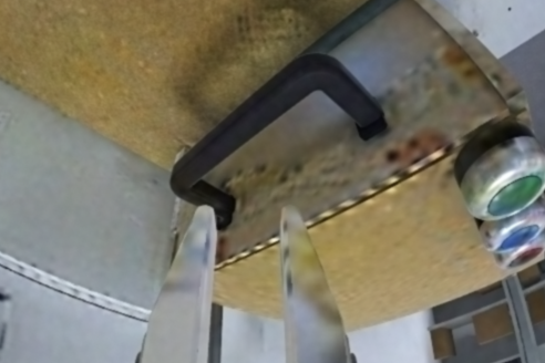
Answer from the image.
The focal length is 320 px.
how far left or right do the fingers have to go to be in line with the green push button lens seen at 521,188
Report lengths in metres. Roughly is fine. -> right 0.17 metres
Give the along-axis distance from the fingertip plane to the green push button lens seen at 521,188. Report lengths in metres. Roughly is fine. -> 0.04 metres
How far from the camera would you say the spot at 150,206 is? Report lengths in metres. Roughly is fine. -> 0.47 metres
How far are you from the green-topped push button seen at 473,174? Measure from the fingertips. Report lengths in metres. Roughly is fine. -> 0.15 metres
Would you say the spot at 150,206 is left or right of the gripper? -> left
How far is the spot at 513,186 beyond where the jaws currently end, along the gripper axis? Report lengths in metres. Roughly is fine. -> 0.04 metres
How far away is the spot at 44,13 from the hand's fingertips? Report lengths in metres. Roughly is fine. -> 0.39 metres
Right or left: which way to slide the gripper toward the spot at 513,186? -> right
